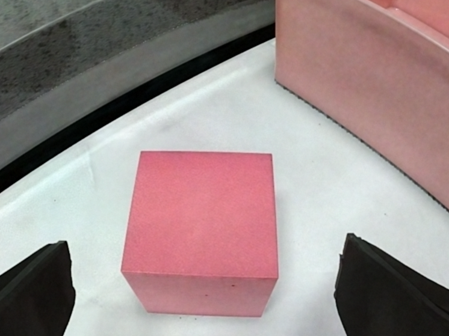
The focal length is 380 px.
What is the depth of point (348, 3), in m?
0.172
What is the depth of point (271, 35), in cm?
34.4
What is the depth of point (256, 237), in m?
0.147
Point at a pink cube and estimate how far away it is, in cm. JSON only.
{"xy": [191, 255], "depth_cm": 14.4}
